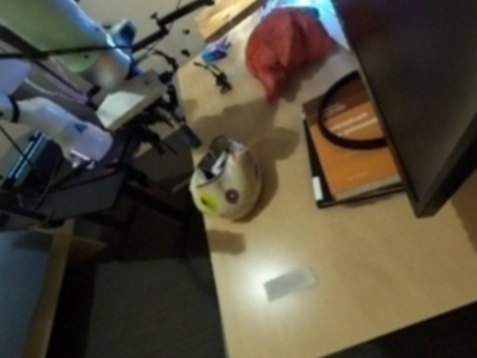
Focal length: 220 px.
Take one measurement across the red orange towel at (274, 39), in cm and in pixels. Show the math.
Real span ≈ 17.5 cm
Edge pixels: (259, 22), (299, 67)
Span in the image = sqrt((299 - 259)^2 + (67 - 22)^2) = 60 px
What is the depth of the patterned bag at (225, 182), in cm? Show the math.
Real span ≈ 17.1 cm
Edge pixels: (210, 214), (244, 146)
Span in the image = sqrt((244 - 210)^2 + (214 - 146)^2) = 76 px
Distance from the camera = focal length * real span / span in the image = 220 * 17.1 / 76 = 49.5 cm
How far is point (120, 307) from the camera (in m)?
1.568
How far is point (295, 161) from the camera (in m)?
0.519
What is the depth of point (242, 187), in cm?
45.7
